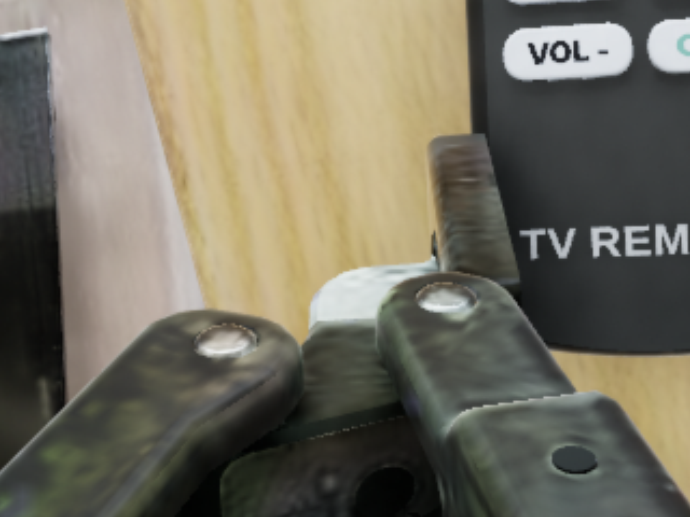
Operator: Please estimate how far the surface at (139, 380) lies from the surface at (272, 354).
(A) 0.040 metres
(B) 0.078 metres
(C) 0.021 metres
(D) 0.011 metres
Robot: D
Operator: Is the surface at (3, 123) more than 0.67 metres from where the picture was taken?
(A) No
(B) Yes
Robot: B
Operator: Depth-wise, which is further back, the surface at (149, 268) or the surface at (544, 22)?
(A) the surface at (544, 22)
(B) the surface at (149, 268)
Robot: B
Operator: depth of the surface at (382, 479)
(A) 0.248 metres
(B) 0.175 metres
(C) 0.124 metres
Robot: C
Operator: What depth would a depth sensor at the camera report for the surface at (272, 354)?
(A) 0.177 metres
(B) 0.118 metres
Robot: B
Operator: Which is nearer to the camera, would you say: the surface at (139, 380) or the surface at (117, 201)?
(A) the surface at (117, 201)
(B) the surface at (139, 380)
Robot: B
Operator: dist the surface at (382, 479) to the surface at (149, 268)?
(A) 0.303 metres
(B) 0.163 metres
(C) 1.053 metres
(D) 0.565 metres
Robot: C
